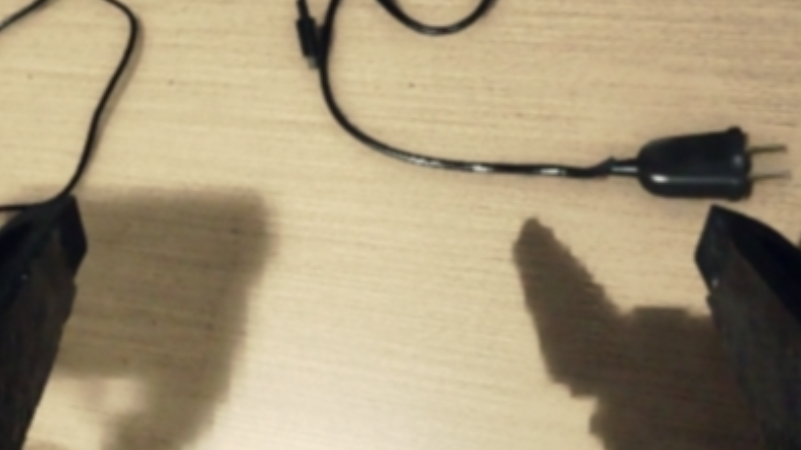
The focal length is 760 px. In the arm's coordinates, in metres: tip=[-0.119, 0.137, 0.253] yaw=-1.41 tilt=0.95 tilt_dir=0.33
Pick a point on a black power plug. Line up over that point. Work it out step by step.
Black power plug: pixel (692, 175)
Going straight down, the gripper lands at: (478, 347)
Error right in the picture ≈ 0.083 m
Error up in the picture ≈ 0.061 m
Picture right, in the arm's axes = (cos(yaw), sin(yaw)) = (cos(-1.41), sin(-1.41)) = (0.160, -0.987)
Picture up, in the arm's axes = (-sin(yaw), cos(yaw)) = (0.987, 0.160)
Move = error right · picture right + error up · picture up = 0.083 · (0.160, -0.987) + 0.061 · (0.987, 0.160) = (0.073, -0.072) m
New position = tip + move = (-0.119, 0.137) + (0.073, -0.072) = (-0.046, 0.065) m
Length of the move = √(0.073² + (-0.072)²) = 0.103 m
Already lined up (within 0.02 m)? 0.103 ≥ 0.02, so no
